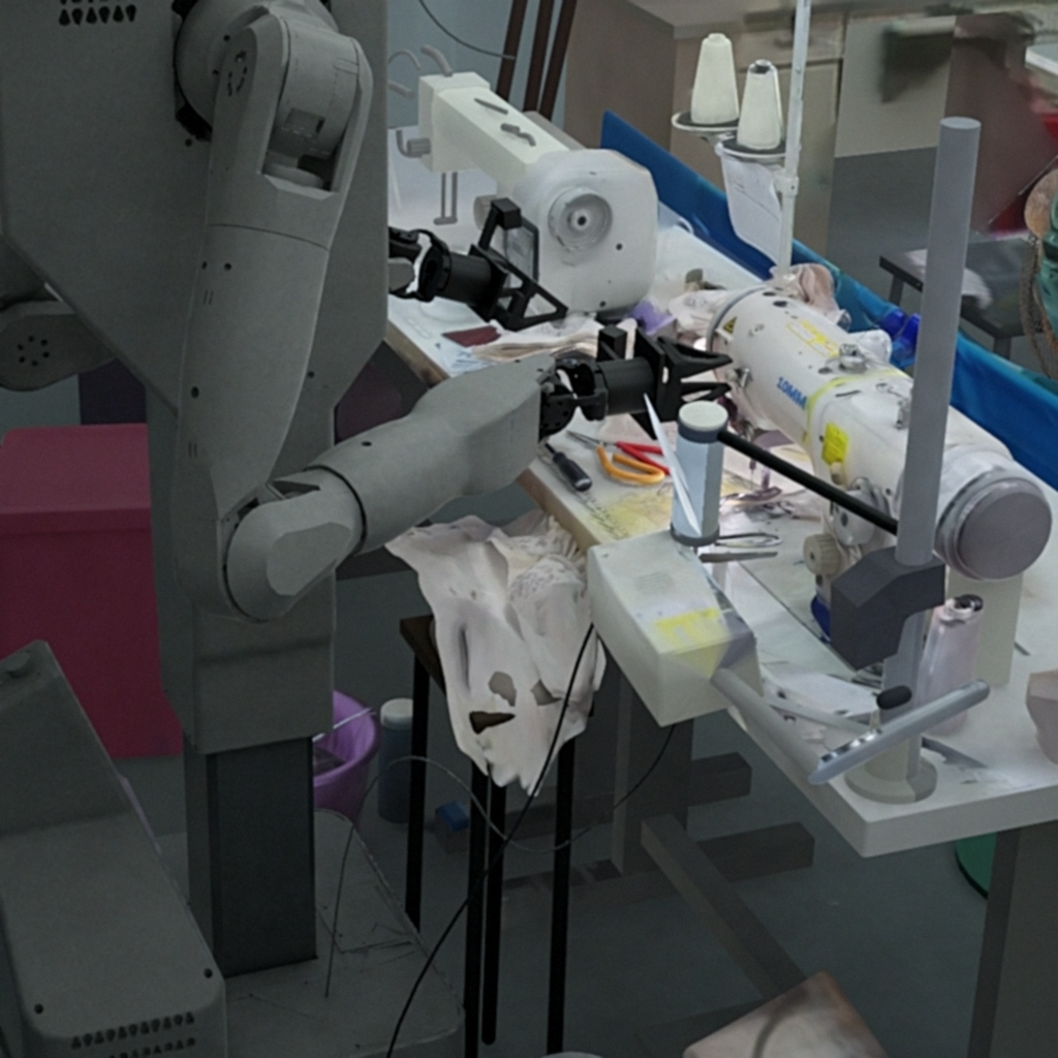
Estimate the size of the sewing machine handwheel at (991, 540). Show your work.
Real size ≈ 9.8 cm
Opposite edges: (965, 568), (1040, 492)
Apparent size = √((1040 − 965)² + (568 − 492)²) = 107 px
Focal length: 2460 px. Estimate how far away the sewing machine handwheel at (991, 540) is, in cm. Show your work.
Distance = focal length × real size ÷ apparent size = 2460 × 9.8 ÷ 107 = 225.3 cm
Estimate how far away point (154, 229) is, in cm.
237.1
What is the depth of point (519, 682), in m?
2.632
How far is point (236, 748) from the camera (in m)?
2.665
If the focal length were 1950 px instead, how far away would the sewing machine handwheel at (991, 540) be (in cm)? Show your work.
Distance = focal length × real size ÷ apparent size = 1950 × 9.8 ÷ 107 = 178.6 cm
